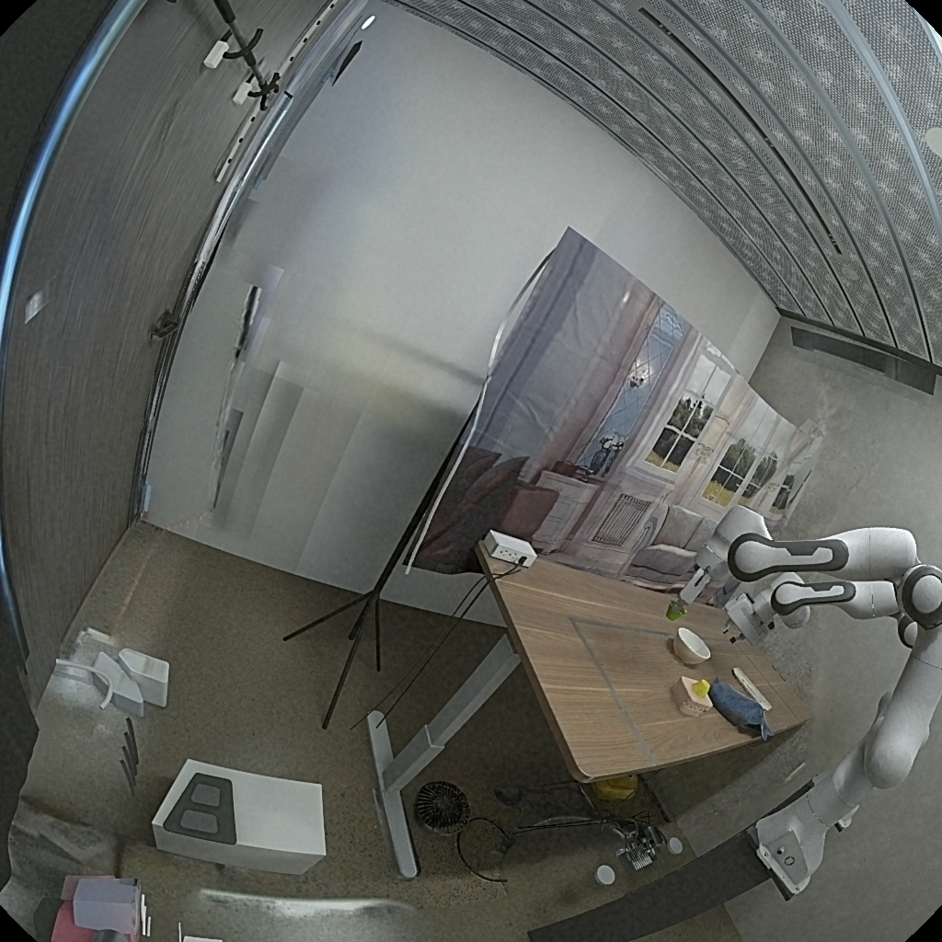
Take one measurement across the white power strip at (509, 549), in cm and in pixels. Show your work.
Physical size: about 15.9 cm
Edge pixels: (483, 541), (535, 558)
Size in the image = sqrt((535 - 483)^2 + (558 - 541)^2) = 55 px
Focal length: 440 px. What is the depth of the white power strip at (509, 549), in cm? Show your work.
Depth = focal length * physical size / size in the image = 440 * 15.9 / 55 = 127.2 cm
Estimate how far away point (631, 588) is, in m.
1.524
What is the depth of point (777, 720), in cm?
110.0
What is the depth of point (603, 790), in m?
1.551
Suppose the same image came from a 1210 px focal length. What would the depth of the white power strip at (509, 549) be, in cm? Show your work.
Depth = focal length * physical size / size in the image = 1210 * 15.9 / 55 = 349.8 cm
